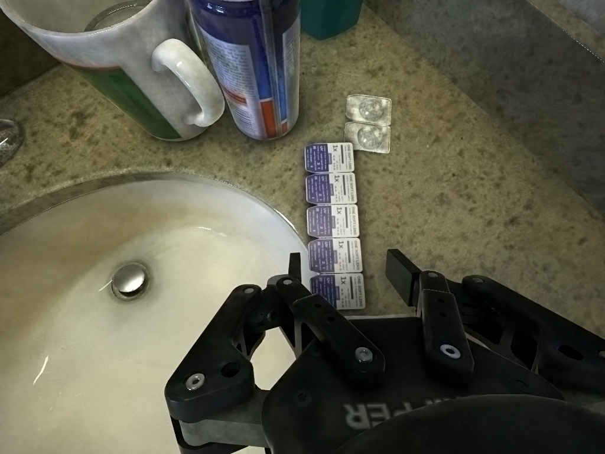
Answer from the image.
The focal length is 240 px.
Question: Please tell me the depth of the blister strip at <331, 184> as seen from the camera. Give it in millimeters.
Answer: 210 mm

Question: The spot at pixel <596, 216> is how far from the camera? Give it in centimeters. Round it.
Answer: 22 cm

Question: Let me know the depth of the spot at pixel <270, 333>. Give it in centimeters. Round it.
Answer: 30 cm

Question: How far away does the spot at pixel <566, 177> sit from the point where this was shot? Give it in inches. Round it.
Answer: 9 in

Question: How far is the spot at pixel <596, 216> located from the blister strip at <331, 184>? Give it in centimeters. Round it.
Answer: 25 cm

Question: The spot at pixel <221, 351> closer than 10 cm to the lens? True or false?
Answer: true

